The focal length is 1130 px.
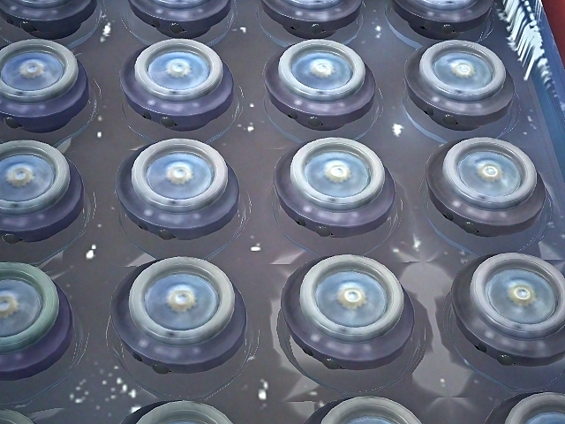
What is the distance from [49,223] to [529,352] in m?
0.144

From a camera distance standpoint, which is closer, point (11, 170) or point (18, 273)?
point (18, 273)

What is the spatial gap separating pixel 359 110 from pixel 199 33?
7.8 cm

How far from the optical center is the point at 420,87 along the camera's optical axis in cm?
38.7

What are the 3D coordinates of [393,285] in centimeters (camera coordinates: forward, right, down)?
(32.6, 3.2, 2.1)

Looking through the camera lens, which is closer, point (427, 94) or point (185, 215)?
point (185, 215)

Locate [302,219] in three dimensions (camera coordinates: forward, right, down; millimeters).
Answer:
(346, 6, 2)

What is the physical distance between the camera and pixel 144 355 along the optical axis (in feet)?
1.014

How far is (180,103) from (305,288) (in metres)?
0.087

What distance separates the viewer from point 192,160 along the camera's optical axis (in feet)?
1.170

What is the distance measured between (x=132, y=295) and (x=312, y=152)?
79 millimetres

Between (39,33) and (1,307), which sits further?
(39,33)

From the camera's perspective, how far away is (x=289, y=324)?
0.319 metres

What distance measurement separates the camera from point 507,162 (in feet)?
1.196

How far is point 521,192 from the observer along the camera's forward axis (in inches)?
13.91

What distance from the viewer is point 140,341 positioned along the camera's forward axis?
312mm

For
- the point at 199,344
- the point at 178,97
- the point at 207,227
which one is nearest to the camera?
the point at 199,344

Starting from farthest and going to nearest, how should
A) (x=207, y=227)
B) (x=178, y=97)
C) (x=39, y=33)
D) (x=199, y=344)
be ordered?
(x=39, y=33)
(x=178, y=97)
(x=207, y=227)
(x=199, y=344)

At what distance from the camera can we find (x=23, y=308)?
0.314 meters

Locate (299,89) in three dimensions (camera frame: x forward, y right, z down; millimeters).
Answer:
(378, 6, -41)

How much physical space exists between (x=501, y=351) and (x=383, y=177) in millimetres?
69

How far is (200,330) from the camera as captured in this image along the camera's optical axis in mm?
311

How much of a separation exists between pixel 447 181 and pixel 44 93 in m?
0.133
